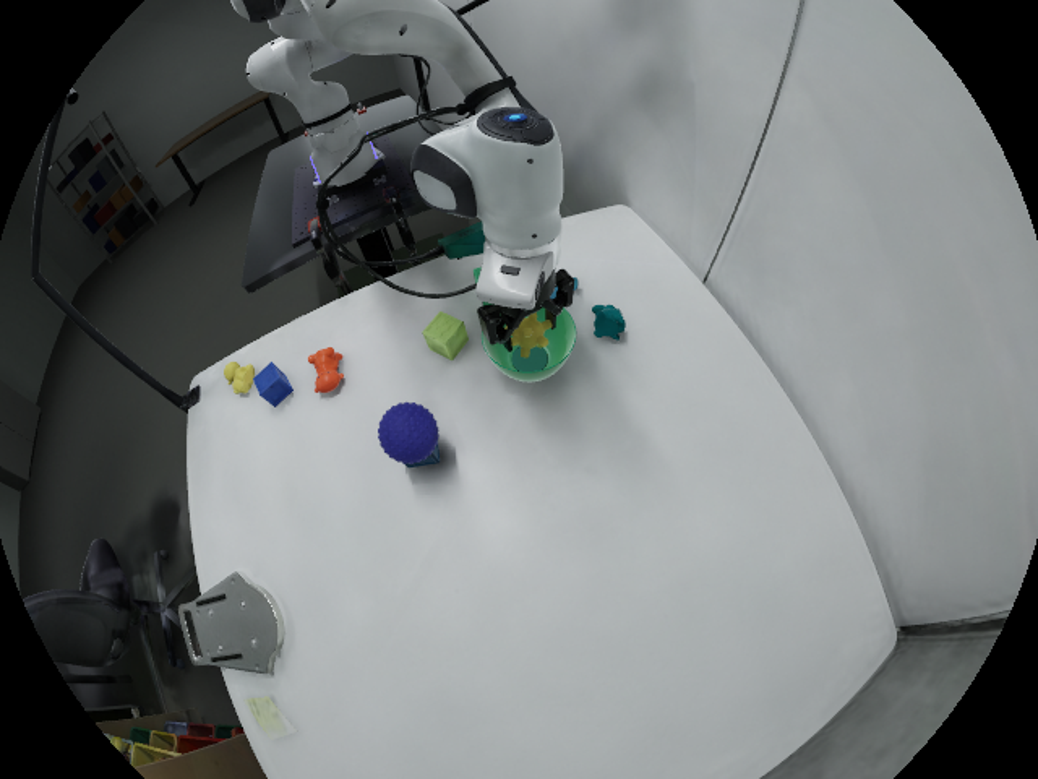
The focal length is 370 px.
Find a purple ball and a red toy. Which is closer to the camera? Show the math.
Purple ball: pixel (396, 434), depth ≈ 45.7 cm
Red toy: pixel (326, 385), depth ≈ 61.4 cm
Compare the depths: 45.7 < 61.4
Answer: purple ball
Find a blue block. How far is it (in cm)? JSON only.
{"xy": [274, 385], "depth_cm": 60.1}
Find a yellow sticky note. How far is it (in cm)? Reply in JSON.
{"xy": [255, 705], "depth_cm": 36.3}
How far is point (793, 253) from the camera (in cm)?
46.4
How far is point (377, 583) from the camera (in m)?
0.485
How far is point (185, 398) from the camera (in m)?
0.646
